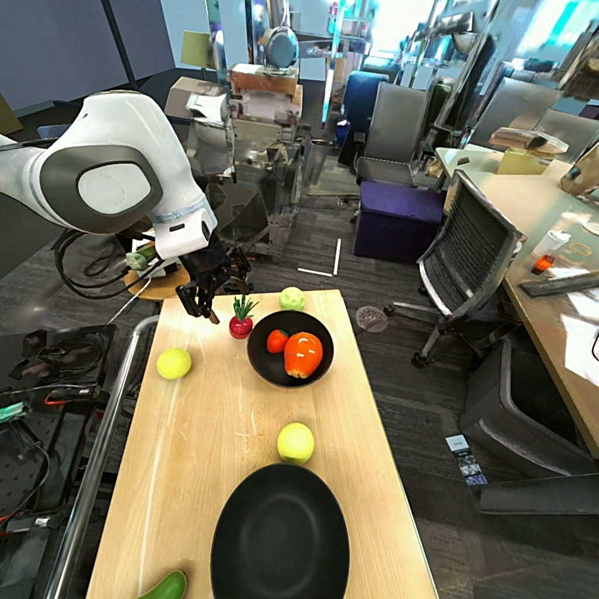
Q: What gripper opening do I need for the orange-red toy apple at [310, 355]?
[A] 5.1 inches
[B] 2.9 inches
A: [B] 2.9 inches
